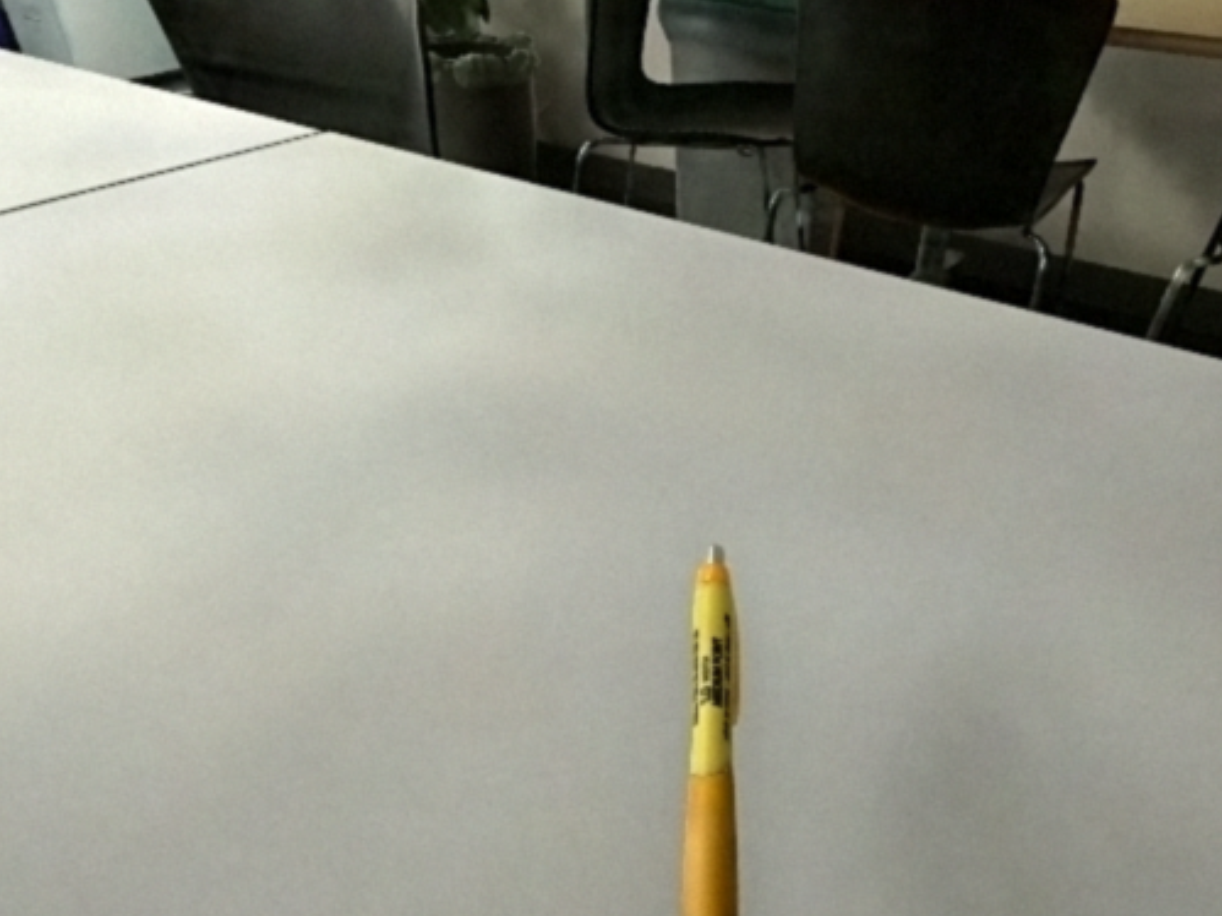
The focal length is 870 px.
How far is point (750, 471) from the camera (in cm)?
35.1
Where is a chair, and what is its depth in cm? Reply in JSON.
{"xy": [904, 106], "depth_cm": 130.8}
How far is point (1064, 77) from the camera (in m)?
1.212
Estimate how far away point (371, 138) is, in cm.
112.9
